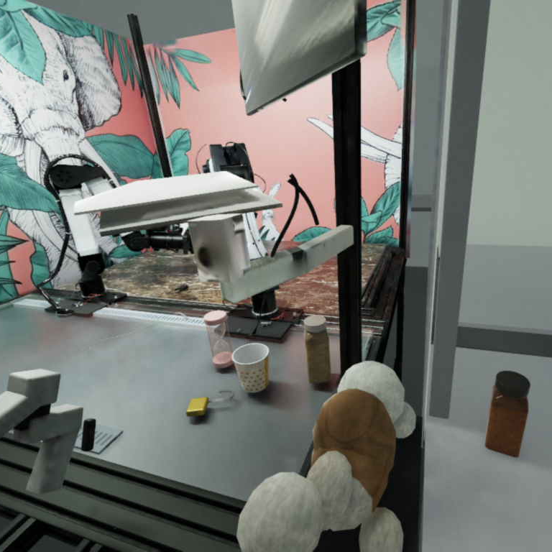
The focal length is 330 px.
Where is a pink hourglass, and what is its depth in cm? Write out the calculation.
Pixel: (214, 330)
Edge pixels: (213, 311), (225, 367)
Apparent span = √((225 - 213)² + (367 - 311)²) = 57 px
Actual span ≈ 11.8 cm
Depth = focal length × actual span / apparent span = 330 × 11.8 / 57 = 68.3 cm
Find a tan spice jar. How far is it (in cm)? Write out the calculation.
Pixel: (313, 348)
Edge pixels: (314, 315), (320, 382)
Apparent span = √((320 - 314)² + (382 - 315)²) = 67 px
Actual span ≈ 12.6 cm
Depth = focal length × actual span / apparent span = 330 × 12.6 / 67 = 62.1 cm
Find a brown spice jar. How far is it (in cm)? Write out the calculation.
Pixel: (511, 420)
Edge pixels: (502, 453), (514, 371)
Apparent span = √((514 - 502)² + (453 - 371)²) = 83 px
Actual span ≈ 11.7 cm
Depth = focal length × actual span / apparent span = 330 × 11.7 / 83 = 46.5 cm
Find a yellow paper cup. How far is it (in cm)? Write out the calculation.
Pixel: (256, 377)
Edge pixels: (250, 343), (250, 392)
Apparent span = 392 - 343 = 49 px
Actual span ≈ 8.8 cm
Depth = focal length × actual span / apparent span = 330 × 8.8 / 49 = 59.3 cm
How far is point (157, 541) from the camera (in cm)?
38.0
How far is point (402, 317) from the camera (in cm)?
159.4
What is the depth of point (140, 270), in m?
1.316
